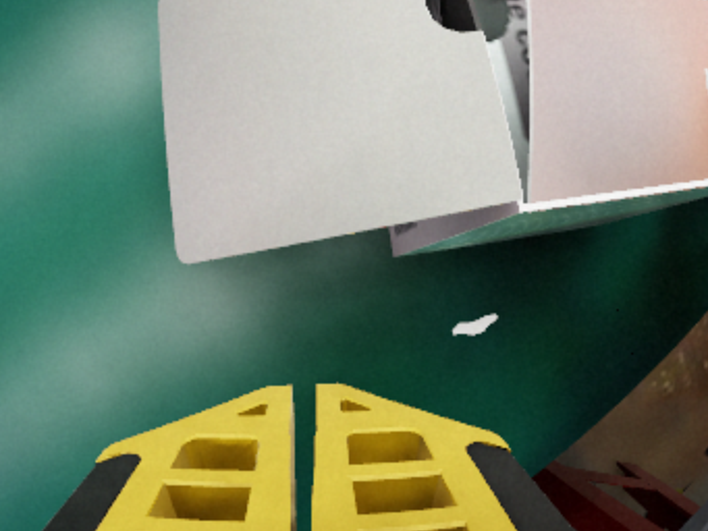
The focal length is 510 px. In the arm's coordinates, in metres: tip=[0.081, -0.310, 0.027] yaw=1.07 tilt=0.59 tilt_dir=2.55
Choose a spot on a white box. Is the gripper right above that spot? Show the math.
White box: pixel (345, 19)
Spot straight below the gripper: (292, 352)
Offset right in the picture ≈ 0.011 m
Offset up in the picture ≈ 0.076 m
Picture right, in the arm's axes = (cos(yaw), sin(yaw)) = (cos(1.07), sin(1.07)) = (0.480, 0.877)
Picture up, in the arm's axes = (-sin(yaw), cos(yaw)) = (-0.877, 0.480)
Move = offset right × picture right + offset up × picture up = 0.011 × (0.480, 0.877) + 0.076 × (-0.877, 0.480) = (-0.061, 0.046) m
Target = tip + move = (0.081, -0.310) + (-0.061, 0.046) = (0.020, -0.264) m
Distance to move = √((-0.061)² + 0.046²) = 0.076 m
Lined up (within 0.02 m)? 0.076 ≥ 0.02, so no
